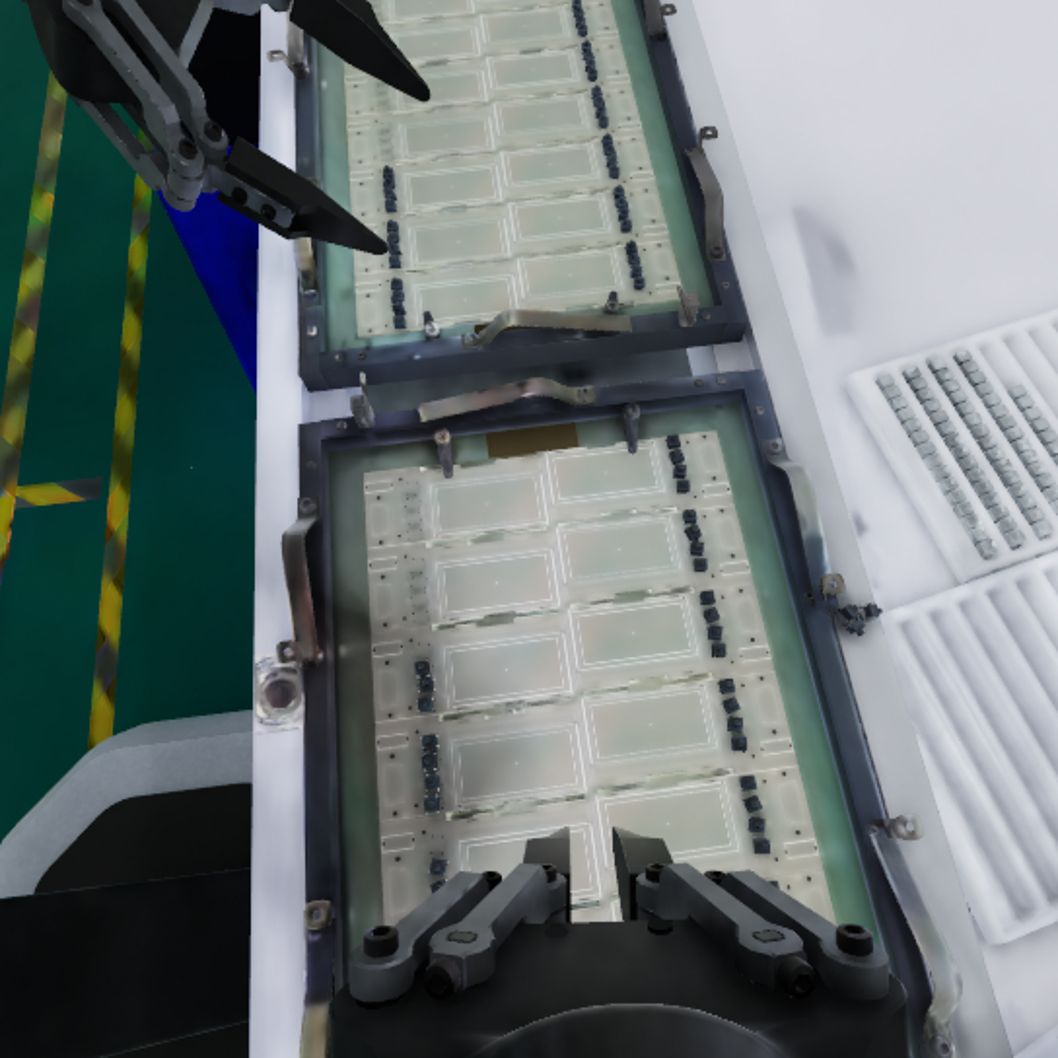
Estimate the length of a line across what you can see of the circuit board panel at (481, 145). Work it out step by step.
True size ~ 18.7 cm
Edges: (348, 161), (641, 127)
Size in the image = sqrt((641 - 348)**2 + (161 - 127)**2) = 295 px
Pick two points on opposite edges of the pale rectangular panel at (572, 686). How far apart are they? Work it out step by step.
True size ~ 18.7 cm
Edges: (373, 696), (775, 677)
Size in the image = sqrt((775 - 373)**2 + (696 - 677)**2) = 402 px
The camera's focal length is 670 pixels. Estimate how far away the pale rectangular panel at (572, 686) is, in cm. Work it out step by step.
Depth = focal length * true size / size in the image = 670 * 18.7 / 402 = 31.2 cm
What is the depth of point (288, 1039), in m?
0.262
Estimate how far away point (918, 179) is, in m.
0.486
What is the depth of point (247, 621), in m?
1.094
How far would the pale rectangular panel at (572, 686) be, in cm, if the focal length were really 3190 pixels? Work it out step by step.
Depth = focal length * true size / size in the image = 3190 * 18.7 / 402 = 148.4 cm
